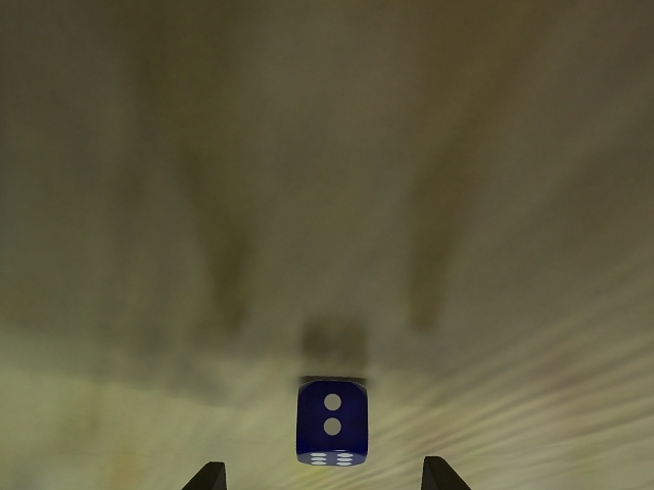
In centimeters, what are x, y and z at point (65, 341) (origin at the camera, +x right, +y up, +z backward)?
(-4.0, -1.5, -9.3)

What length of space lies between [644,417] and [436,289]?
0.244 feet

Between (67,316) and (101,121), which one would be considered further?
(67,316)

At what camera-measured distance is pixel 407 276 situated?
0.073 meters

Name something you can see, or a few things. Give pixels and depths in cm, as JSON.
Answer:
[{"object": "blue die", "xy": [341, 413], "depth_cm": 10.1}]

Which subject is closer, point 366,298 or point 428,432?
point 366,298

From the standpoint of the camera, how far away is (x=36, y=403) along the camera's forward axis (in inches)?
4.76

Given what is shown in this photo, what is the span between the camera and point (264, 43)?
0.143 feet

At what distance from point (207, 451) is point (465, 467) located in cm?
7.0

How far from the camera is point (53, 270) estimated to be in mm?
73

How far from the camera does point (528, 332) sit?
3.42 inches

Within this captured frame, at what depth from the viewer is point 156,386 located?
0.362ft

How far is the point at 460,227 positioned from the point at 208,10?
1.37 inches

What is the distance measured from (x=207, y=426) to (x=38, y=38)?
0.106 meters

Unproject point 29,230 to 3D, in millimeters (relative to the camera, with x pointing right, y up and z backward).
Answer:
(-33, 2, -66)

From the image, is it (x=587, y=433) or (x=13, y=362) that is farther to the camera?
(x=587, y=433)

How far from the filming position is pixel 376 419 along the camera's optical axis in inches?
4.97

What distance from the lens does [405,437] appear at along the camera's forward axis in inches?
5.47
